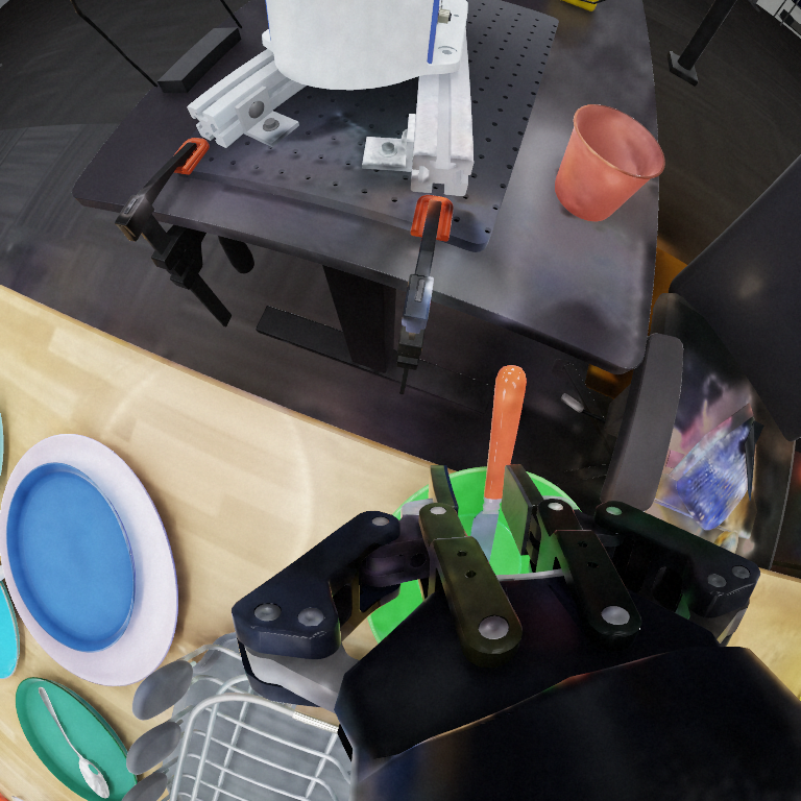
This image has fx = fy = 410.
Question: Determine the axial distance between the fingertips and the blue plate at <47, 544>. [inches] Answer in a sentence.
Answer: Projected onto the approach axis, the distance from the fingertips to the blue plate at <47, 544> comes to 3.5 inches.

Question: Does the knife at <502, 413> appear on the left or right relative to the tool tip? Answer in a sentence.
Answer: With respect to the fingers, the knife at <502, 413> is located on the right.

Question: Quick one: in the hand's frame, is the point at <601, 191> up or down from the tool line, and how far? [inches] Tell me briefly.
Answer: Go 6.8 inches up.

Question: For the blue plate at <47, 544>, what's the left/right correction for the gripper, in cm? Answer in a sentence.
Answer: The sideways correction needed to align the end effector with the blue plate at <47, 544> is 38.7 centimetres to the left.

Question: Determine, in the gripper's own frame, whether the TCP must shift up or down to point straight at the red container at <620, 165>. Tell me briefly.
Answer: You'd move up.

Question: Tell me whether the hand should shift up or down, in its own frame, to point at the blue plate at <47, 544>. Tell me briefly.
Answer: Move the gripper down.

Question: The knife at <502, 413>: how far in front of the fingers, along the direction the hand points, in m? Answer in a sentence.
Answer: The gripper's remaining advance to be level with the knife at <502, 413> is 0.064 metres.

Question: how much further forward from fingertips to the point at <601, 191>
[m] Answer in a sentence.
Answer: To be level with the point at <601, 191>, the gripper must still advance 0.139 metres.

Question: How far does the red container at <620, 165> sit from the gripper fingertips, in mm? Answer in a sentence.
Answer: The straight-line distance between the gripper tips and the red container at <620, 165> is 315 millimetres.

